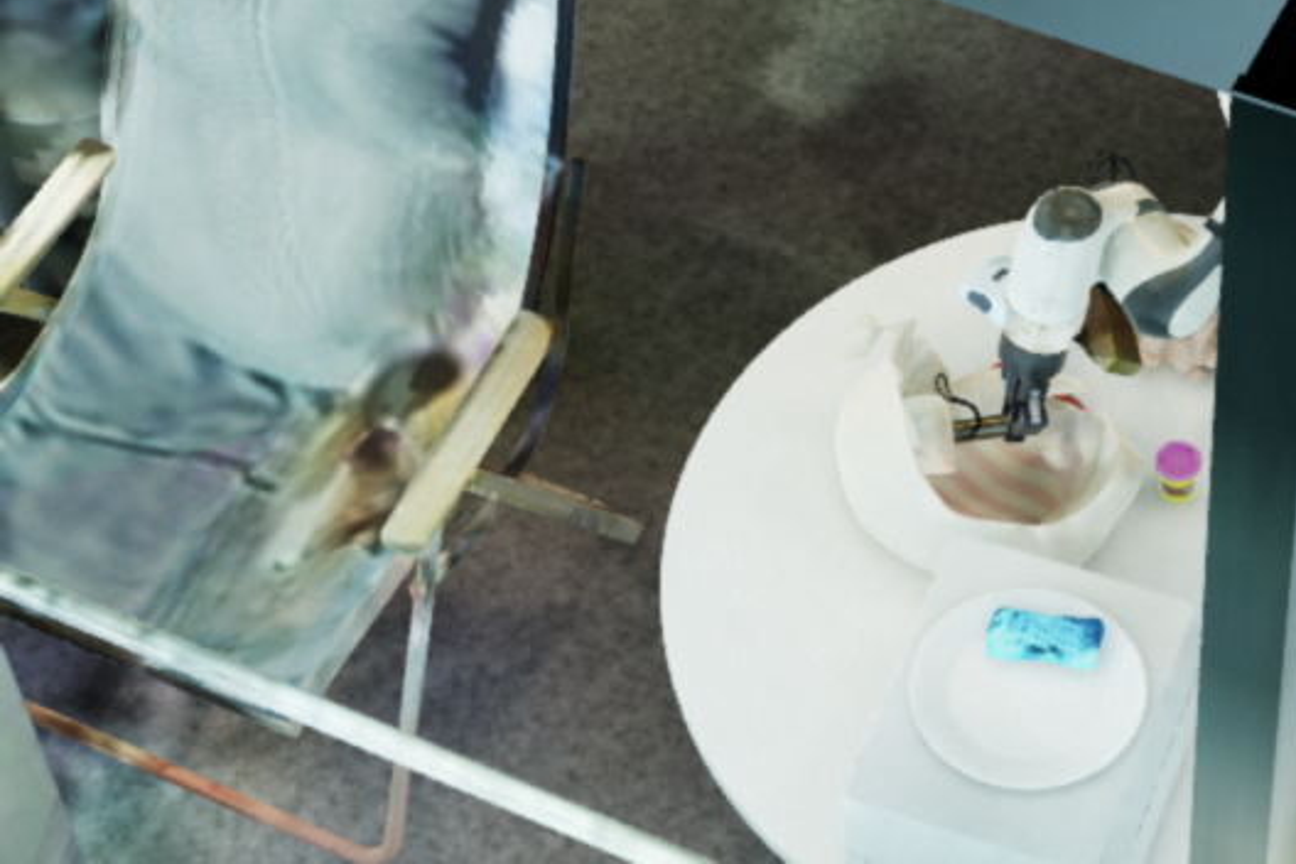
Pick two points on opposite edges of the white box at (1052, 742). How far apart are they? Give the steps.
Actual size ≈ 31.8 cm
Endpoints: (886, 693), (1175, 778)
Size in the image = √((1175 − 886)² + (778 − 693)²) = 301 px
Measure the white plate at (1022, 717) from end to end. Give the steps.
Actual size ≈ 23.7 cm
Endpoints: (908, 689), (1146, 689)
Size in the image = 1146 − 908 = 238 px
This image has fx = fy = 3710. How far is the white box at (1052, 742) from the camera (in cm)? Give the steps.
Distance from the camera = focal length × actual size ÷ size in the image = 3710 × 31.8 ÷ 301 = 392.0 cm
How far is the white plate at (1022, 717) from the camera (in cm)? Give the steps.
Distance from the camera = focal length × actual size ÷ size in the image = 3710 × 23.7 ÷ 238 = 369.4 cm
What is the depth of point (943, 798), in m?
3.63
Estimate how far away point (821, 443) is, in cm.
411.7
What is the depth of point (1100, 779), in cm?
363.1
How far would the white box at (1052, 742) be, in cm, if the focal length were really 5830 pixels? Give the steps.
Distance from the camera = focal length × actual size ÷ size in the image = 5830 × 31.8 ÷ 301 = 615.9 cm
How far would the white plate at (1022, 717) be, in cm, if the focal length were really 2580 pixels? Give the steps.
Distance from the camera = focal length × actual size ÷ size in the image = 2580 × 23.7 ÷ 238 = 256.9 cm
